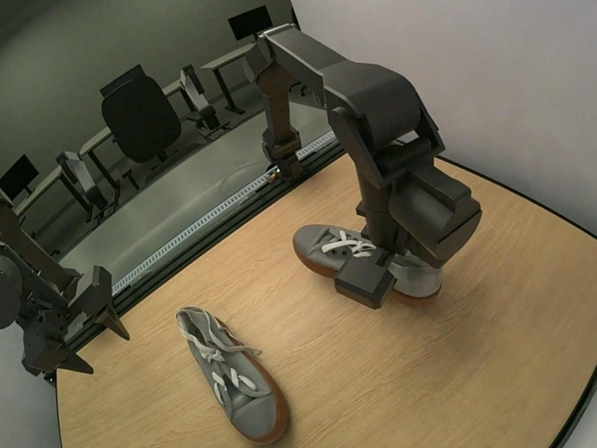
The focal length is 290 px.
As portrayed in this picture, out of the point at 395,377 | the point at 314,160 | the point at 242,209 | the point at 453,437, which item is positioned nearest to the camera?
the point at 453,437

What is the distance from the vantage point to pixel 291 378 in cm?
39.0

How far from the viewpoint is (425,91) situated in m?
0.59

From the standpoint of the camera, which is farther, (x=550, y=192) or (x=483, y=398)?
(x=550, y=192)

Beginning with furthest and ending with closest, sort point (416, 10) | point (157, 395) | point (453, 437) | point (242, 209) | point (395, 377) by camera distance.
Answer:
point (242, 209), point (416, 10), point (157, 395), point (395, 377), point (453, 437)

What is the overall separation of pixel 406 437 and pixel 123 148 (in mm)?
2111

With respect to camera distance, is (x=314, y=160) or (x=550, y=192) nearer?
(x=550, y=192)

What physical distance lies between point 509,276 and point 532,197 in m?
0.25

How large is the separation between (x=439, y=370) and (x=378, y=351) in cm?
9.2

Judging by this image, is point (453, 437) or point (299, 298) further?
point (299, 298)

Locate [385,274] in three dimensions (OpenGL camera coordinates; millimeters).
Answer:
(94, -54, -298)

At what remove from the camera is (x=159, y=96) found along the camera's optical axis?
68.52 inches

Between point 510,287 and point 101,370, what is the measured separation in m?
0.82

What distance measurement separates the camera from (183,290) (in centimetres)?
58.6

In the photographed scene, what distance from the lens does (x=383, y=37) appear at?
1.902 ft

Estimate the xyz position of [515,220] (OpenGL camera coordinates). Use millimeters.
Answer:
(406, 6, -437)

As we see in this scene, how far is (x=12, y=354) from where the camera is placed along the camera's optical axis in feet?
1.45

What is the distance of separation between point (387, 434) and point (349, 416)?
2.30 inches

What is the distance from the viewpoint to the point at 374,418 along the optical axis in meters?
0.31

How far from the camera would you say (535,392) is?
24.7cm

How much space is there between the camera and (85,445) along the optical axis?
0.36m

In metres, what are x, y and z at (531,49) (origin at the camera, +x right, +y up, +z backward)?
(0.393, 0.295, -0.312)

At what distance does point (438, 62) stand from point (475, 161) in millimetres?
247
